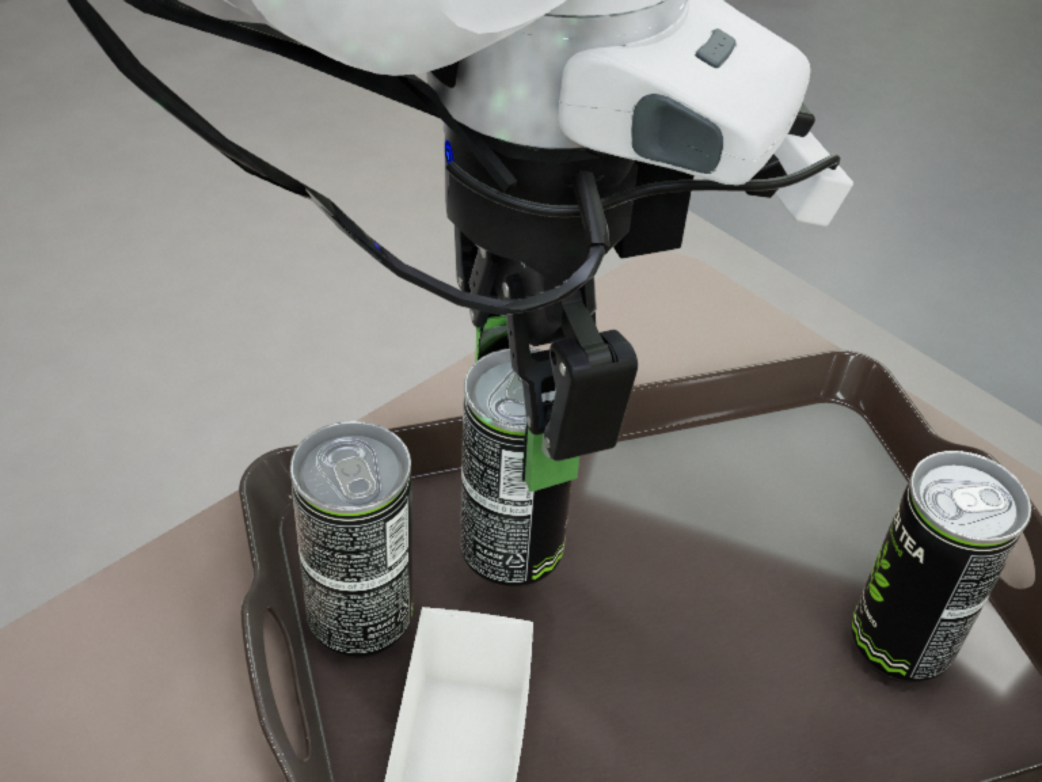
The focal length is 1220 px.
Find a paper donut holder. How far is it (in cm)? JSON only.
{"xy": [486, 679], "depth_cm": 59.0}
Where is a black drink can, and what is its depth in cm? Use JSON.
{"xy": [913, 576], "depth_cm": 55.4}
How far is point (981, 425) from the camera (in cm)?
202.1
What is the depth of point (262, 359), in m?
2.039
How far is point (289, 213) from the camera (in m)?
2.329
